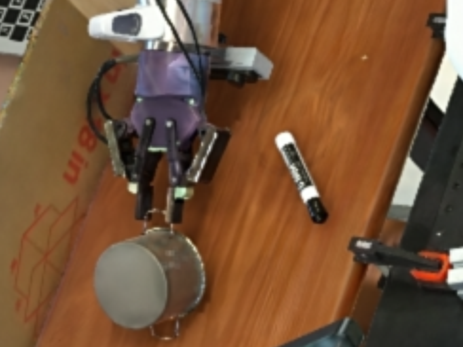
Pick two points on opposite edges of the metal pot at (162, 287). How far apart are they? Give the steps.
Physical size ~ 11.5 cm
Edges: (112, 320), (195, 244)
Apparent size = sqrt((195 - 112)**2 + (320 - 244)**2) = 113 px
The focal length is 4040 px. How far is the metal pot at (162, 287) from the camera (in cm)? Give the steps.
Distance from the camera = focal length * physical size / apparent size = 4040 * 11.5 / 113 = 411.2 cm
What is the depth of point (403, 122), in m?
4.17
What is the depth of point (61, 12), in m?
4.25
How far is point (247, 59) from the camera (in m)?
4.18
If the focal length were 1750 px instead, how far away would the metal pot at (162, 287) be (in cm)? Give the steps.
Distance from the camera = focal length * physical size / apparent size = 1750 * 11.5 / 113 = 178.1 cm
